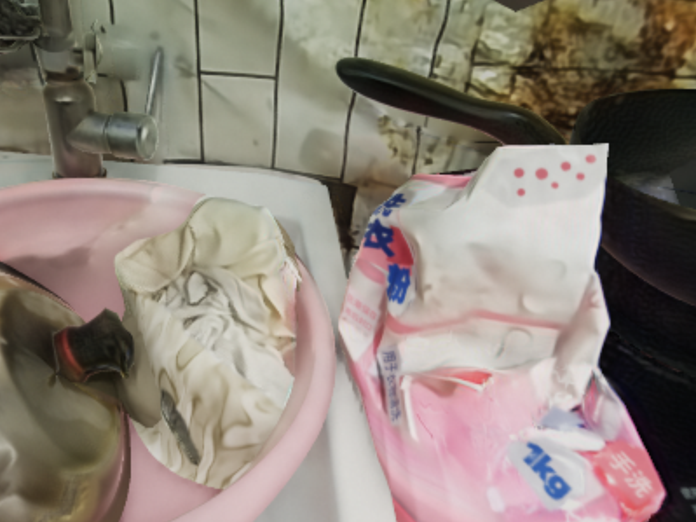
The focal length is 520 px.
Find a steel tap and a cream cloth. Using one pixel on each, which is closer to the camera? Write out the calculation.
Steel tap: pixel (75, 140), depth: about 46.3 cm
Cream cloth: pixel (211, 278), depth: about 41.9 cm
Compare the depths: 41.9 < 46.3
Closer to the camera: cream cloth
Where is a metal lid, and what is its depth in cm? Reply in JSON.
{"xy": [42, 435], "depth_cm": 33.7}
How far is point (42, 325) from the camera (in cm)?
39.4
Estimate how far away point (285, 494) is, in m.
0.414
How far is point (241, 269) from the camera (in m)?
0.386
